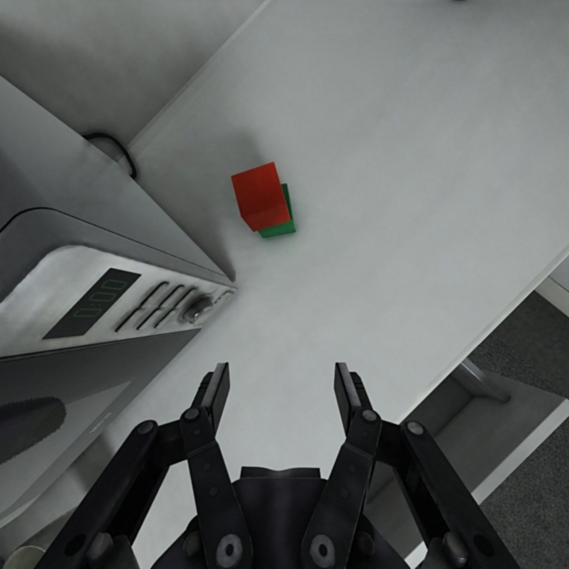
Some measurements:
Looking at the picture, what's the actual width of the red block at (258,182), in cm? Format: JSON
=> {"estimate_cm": 4.9}
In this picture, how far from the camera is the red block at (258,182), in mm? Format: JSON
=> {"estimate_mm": 257}
